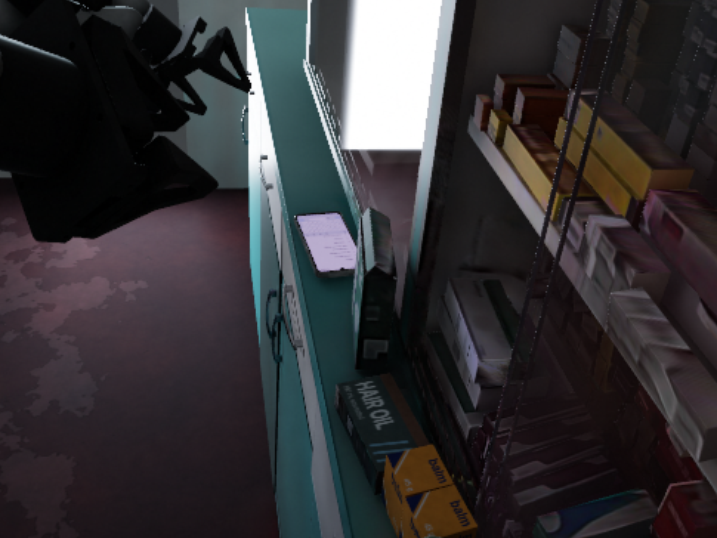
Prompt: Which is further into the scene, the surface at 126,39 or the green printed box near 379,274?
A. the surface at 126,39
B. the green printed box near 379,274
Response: B

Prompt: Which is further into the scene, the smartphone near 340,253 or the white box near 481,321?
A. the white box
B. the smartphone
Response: B

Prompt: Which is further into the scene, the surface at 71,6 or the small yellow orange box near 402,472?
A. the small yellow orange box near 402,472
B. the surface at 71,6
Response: A

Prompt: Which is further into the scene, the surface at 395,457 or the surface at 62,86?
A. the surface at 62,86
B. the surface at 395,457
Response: B

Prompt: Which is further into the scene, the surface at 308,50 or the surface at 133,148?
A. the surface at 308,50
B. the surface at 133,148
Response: A

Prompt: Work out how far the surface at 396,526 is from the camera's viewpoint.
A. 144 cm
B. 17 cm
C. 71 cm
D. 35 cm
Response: C

